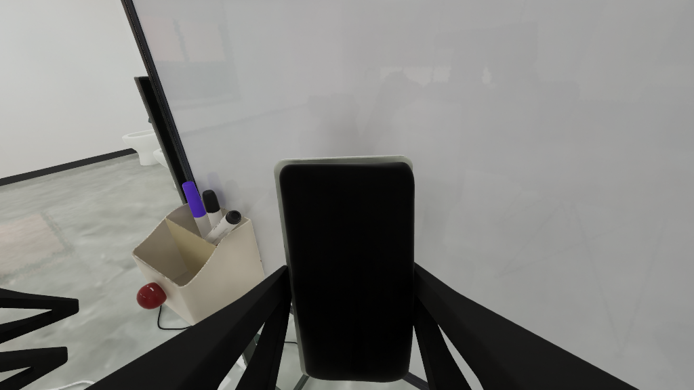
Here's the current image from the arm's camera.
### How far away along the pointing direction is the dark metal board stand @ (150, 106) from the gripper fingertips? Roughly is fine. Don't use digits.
twenty-three centimetres

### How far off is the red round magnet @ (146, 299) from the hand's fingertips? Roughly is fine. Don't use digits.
twenty-nine centimetres

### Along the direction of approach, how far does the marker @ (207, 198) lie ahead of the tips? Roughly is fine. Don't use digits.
nineteen centimetres

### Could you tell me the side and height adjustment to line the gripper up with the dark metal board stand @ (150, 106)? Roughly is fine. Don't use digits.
left twenty-five centimetres, up six centimetres

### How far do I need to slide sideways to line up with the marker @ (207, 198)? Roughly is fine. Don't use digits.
left eighteen centimetres

